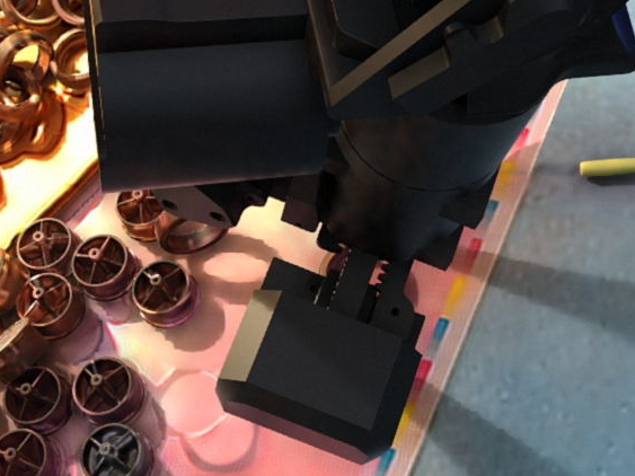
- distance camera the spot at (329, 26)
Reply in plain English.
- It's 29.8 cm away.
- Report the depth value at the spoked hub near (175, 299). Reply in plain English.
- Roughly 51.9 cm from the viewpoint.
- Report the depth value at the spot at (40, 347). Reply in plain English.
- The depth is 51.7 cm.
